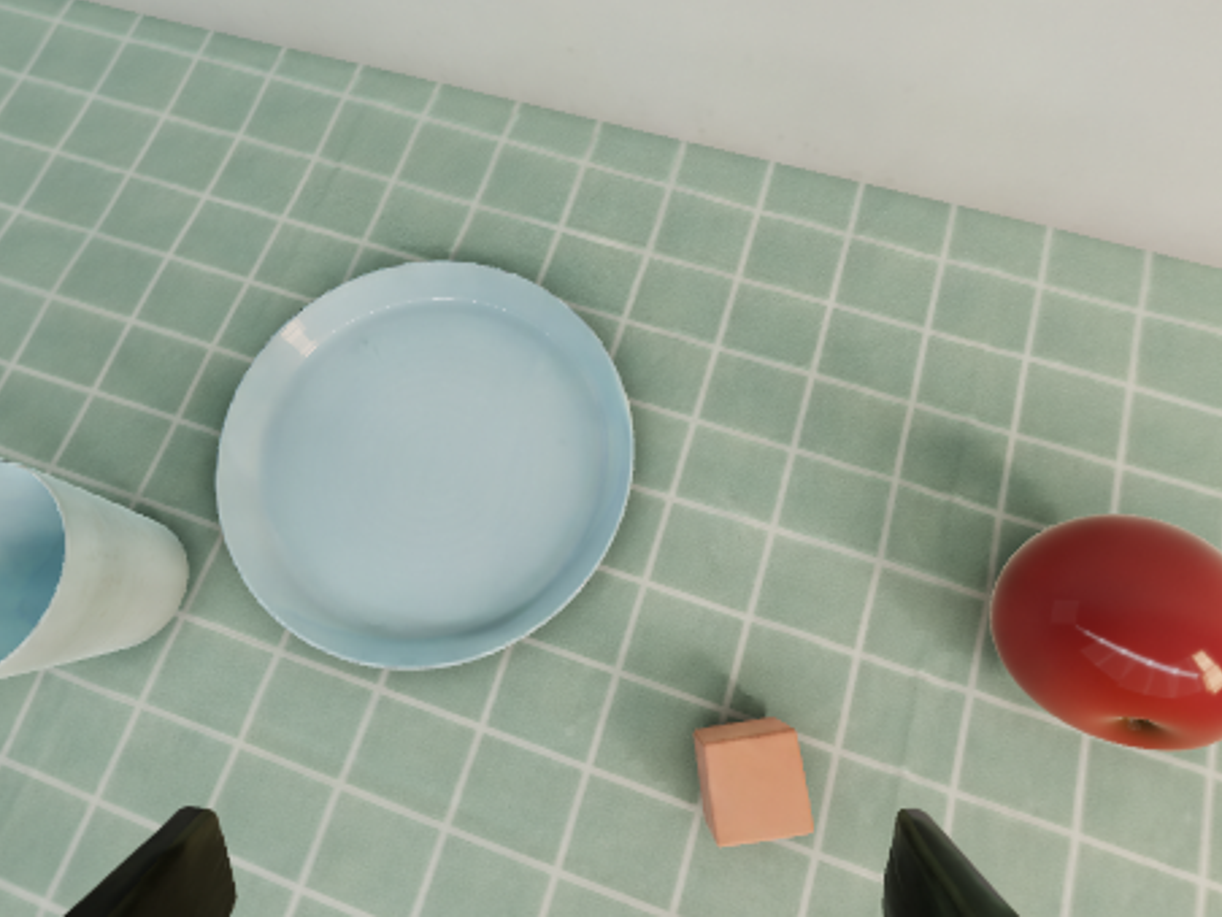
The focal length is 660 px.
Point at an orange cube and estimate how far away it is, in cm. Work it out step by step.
Position in the image: (763, 780)
Endpoints: (700, 789), (803, 773)
Size in the image = sqrt((803 - 700)**2 + (789 - 773)**2) = 104 px
Physical size ~ 3.9 cm
Distance from the camera = focal length * physical size / size in the image = 660 * 3.9 / 104 = 24.8 cm
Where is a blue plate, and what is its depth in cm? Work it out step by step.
Position in the image: (425, 545)
Endpoints: (216, 465), (632, 465)
Size in the image = 632 - 216 = 416 px
Physical size ~ 18.2 cm
Distance from the camera = focal length * physical size / size in the image = 660 * 18.2 / 416 = 28.9 cm
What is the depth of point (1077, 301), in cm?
31.8
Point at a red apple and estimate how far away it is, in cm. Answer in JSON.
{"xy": [1201, 647], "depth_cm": 20.4}
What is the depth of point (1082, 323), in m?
0.315
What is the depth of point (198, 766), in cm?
27.2
